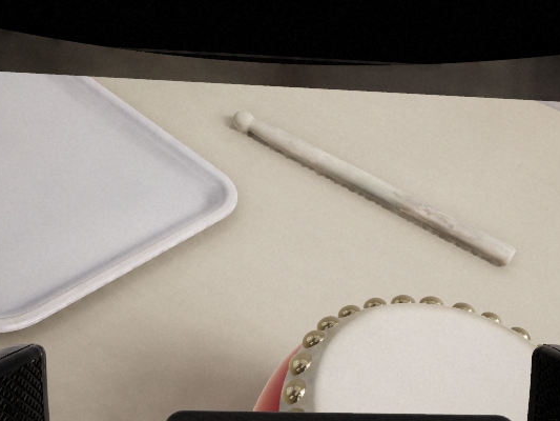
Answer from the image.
How far off is the surface at x=554, y=264 from the drumstick @ x=440, y=224?
Answer: Just about 8.4cm.
Which has more distance from the camera: the surface at x=385, y=355 or the drumstick @ x=440, y=224?
Answer: The drumstick @ x=440, y=224 sits farther back.
depth check: the surface at x=67, y=111 beyond the surface at x=526, y=359? Yes or no?
Answer: Yes.
the surface at x=43, y=392 vs the surface at x=124, y=193, which is further away
Answer: the surface at x=124, y=193
camera to the surface at x=401, y=198 distance pls
Answer: Looks like 47.1cm.
What's the z-distance of the surface at x=554, y=264 from the camera?
Answer: I'd say 46.8cm.
